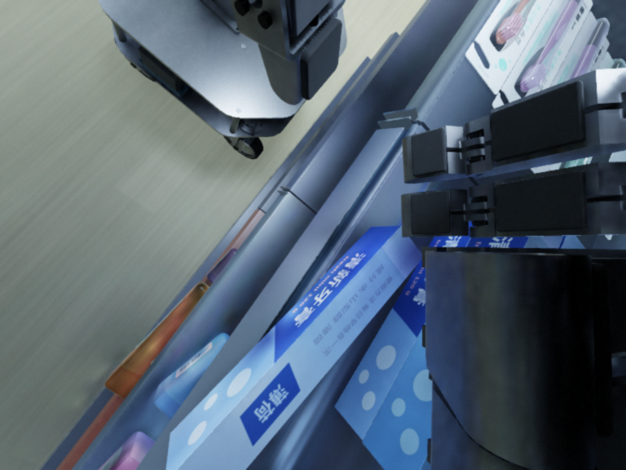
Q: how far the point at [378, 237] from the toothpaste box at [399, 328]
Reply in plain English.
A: Straight-line distance, the point at [378, 237] to the toothpaste box at [399, 328]: 71 mm.
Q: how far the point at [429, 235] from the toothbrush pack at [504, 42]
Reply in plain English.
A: Straight-line distance, the point at [429, 235] to the toothbrush pack at [504, 42]: 262 mm.
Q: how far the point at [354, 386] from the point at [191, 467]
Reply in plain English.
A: Straight-line distance, the point at [354, 386] to the point at [191, 467]: 112 mm.
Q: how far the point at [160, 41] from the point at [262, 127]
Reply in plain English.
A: Straight-line distance, the point at [160, 41] to the point at [262, 127]: 331 mm.
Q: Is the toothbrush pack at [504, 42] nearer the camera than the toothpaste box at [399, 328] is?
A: no
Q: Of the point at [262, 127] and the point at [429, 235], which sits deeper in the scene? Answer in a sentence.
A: When the point at [262, 127] and the point at [429, 235] are compared by camera distance, the farther is the point at [262, 127].
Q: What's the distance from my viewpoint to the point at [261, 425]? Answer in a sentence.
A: From the lens, the point at [261, 425] is about 153 mm away.
